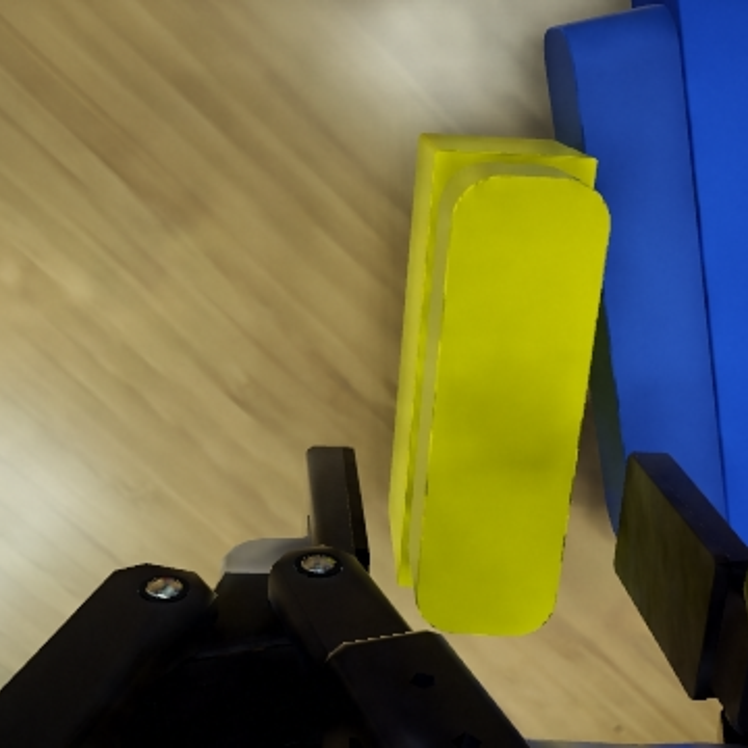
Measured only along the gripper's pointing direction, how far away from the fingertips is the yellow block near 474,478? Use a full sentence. Along the gripper's pointing direction, the yellow block near 474,478 lies ahead of the fingertips by 0.8 in.
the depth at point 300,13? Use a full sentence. The camera is separated from point 300,13 by 8.7 in.
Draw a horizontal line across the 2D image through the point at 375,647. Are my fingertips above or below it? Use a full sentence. In the 2D image, the fingertips are above the point at 375,647.
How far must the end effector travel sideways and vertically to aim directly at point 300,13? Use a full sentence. You point straight at point 300,13 after moving 1.2 in to the left and 3.1 in up.
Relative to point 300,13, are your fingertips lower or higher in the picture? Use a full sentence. The fingertips are lower in the picture.
